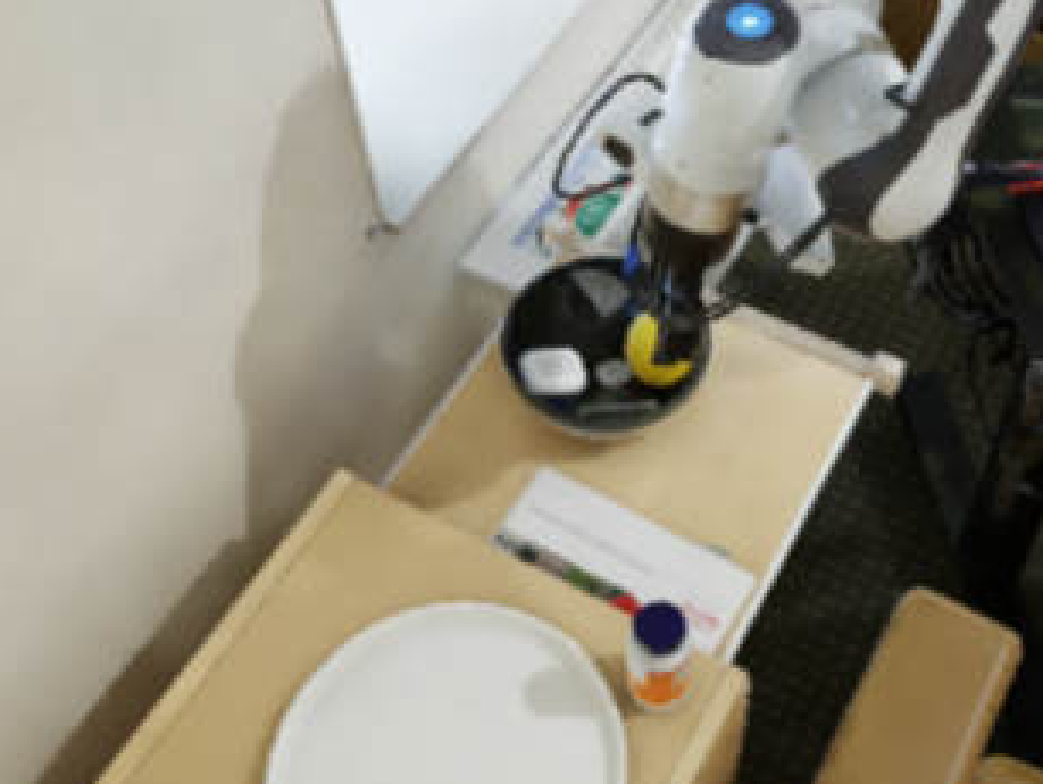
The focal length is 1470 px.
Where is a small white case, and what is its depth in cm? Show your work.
Pixel: (557, 373)
Opposite edges: (521, 371), (586, 371)
Size in the image = 586 - 521 = 65 px
Real size ≈ 5.9 cm
Depth = focal length × real size / size in the image = 1470 × 5.9 / 65 = 133.4 cm
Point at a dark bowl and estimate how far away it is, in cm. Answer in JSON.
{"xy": [601, 427], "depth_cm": 127.5}
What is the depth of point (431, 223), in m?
1.48
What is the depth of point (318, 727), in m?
1.12
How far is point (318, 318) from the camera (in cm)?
134.8
